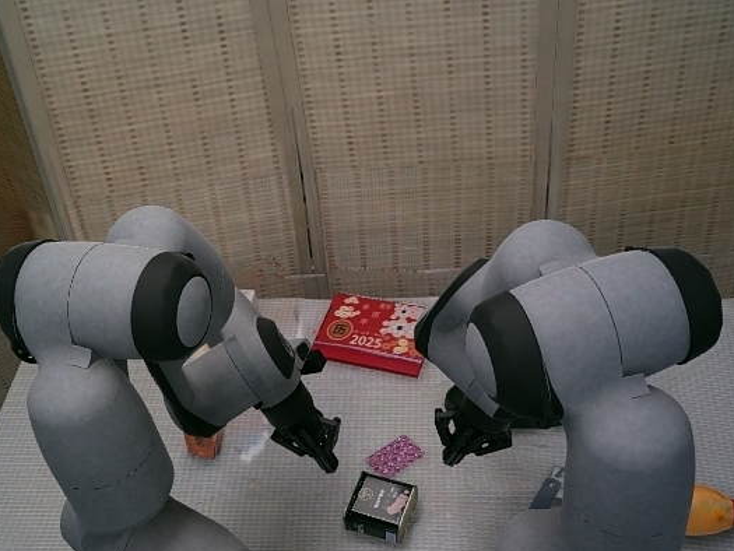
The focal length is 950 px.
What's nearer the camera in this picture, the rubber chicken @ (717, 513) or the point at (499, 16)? Looks like the rubber chicken @ (717, 513).
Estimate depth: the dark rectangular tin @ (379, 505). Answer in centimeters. The dark rectangular tin @ (379, 505) sits about 147 centimetres away.
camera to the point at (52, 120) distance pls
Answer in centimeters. The depth is 179 centimetres.
